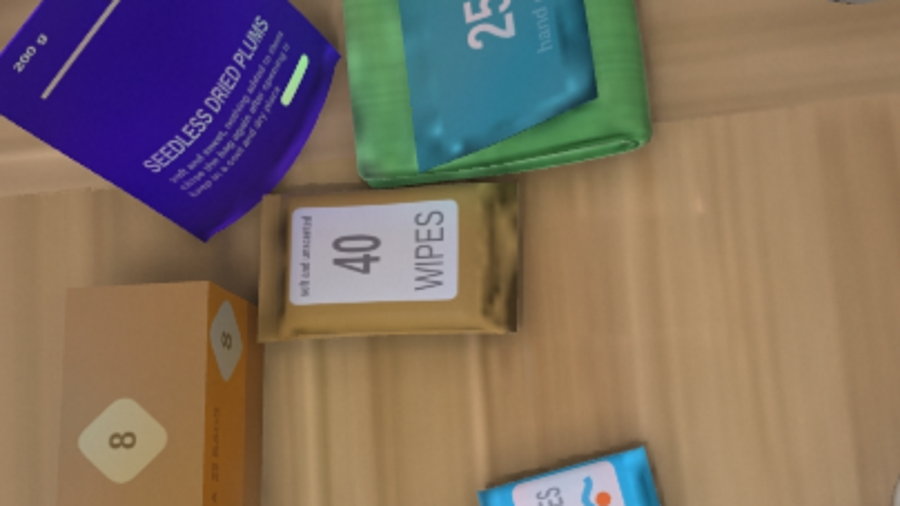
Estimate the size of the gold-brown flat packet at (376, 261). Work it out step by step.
True size ≈ 13.0 cm
Edges: (261, 266), (516, 257)
Size in the image = √((516 - 261)² + (266 - 257)²) = 255 px
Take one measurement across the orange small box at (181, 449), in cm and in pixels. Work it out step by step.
True size ≈ 10.0 cm
Edges: (60, 447), (262, 451)
Size in the image = √((262 - 60)² + (451 - 447)²) = 202 px
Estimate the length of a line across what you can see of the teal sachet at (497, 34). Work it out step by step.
True size ≈ 9.5 cm
Edges: (403, 50), (587, 19)
Size in the image = √((587 - 403)² + (50 - 19)²) = 187 px
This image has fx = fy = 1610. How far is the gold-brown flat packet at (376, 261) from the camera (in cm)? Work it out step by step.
Depth = focal length · true size / size in the image = 1610 · 13.0 / 255 = 82.1 cm
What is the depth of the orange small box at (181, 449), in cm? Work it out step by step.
Depth = focal length · true size / size in the image = 1610 · 10.0 / 202 = 79.7 cm
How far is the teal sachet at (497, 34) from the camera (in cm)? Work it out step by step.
Depth = focal length · true size / size in the image = 1610 · 9.5 / 187 = 81.8 cm
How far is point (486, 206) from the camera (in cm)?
79.9
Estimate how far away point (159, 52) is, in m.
0.730
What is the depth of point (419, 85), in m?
0.808
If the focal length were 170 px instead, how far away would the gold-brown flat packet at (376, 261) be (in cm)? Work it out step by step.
Depth = focal length · true size / size in the image = 170 · 13.0 / 255 = 8.7 cm
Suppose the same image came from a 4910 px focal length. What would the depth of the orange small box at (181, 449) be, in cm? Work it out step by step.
Depth = focal length · true size / size in the image = 4910 · 10.0 / 202 = 243.1 cm
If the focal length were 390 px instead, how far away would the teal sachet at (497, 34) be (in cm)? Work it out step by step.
Depth = focal length · true size / size in the image = 390 · 9.5 / 187 = 19.8 cm
